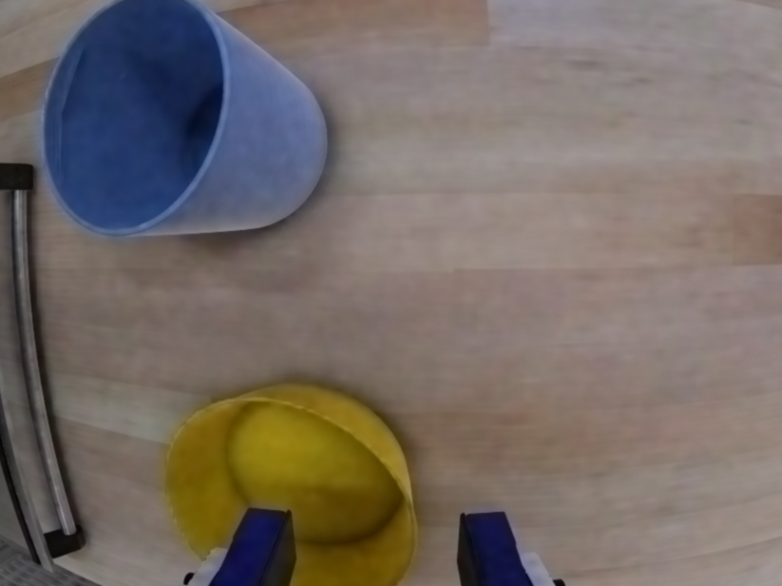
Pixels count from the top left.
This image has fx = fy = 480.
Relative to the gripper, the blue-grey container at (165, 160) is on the left.
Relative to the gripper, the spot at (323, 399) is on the left.
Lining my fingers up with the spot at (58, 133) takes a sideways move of 11.0 cm to the left.
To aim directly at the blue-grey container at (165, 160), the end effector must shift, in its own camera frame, up.
